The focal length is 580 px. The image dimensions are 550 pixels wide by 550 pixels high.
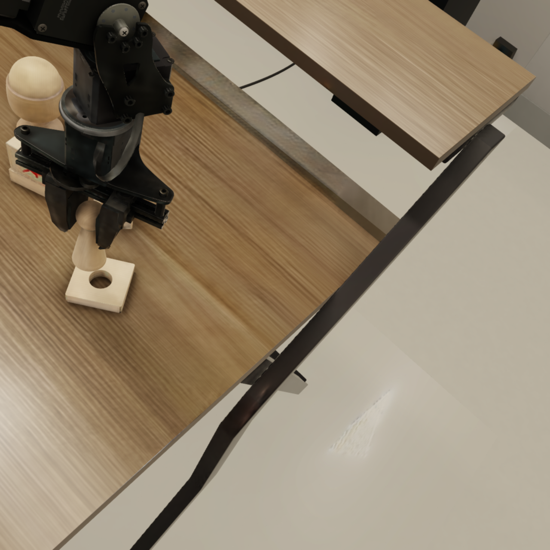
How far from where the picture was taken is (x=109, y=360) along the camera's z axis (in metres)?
0.446

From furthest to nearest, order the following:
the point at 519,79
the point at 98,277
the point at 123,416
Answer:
the point at 519,79 > the point at 98,277 > the point at 123,416

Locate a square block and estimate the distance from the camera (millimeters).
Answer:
[105,300], 462 millimeters

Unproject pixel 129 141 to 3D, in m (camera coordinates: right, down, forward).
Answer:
(-0.077, -0.071, 0.305)

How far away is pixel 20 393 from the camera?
41.6 cm

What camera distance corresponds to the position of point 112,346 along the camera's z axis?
453 mm

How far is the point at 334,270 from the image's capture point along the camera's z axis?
1.808 ft

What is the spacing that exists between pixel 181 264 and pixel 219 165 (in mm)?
131

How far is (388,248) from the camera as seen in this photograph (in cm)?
53.3

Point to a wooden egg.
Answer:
(21,74)

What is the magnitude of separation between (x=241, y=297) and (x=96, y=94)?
25.0 cm

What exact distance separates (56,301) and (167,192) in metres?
0.170

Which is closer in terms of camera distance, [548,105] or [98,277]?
[98,277]

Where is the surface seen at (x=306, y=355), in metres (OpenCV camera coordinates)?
(0.030, 0.075, 0.541)

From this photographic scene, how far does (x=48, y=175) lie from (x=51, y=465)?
0.640ft

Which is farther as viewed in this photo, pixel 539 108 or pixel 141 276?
pixel 539 108

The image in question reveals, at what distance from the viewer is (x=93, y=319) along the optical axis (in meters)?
0.462

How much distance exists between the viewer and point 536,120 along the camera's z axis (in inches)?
78.77

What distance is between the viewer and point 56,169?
0.353m
